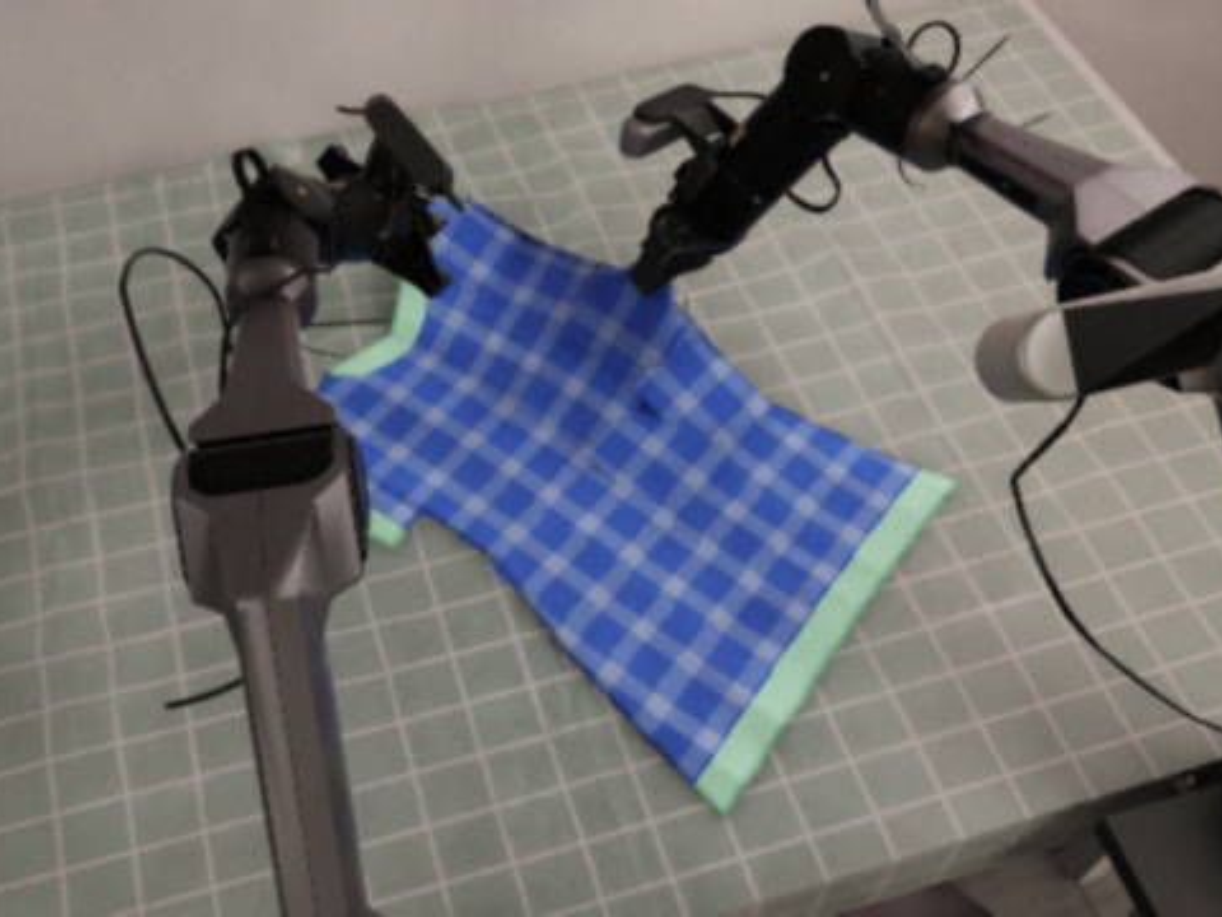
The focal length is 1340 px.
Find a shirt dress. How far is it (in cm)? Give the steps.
Location: (693, 543)
Endpoints: (389, 334), (839, 649)
Size in the image = √((839 - 389)² + (649 - 334)²) = 549 px
Real size ≈ 44.5 cm
Distance from the camera = focal length × real size / size in the image = 1340 × 44.5 / 549 = 108.6 cm
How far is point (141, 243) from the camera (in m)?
1.204
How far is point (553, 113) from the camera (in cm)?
129.1
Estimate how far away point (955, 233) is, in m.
1.182
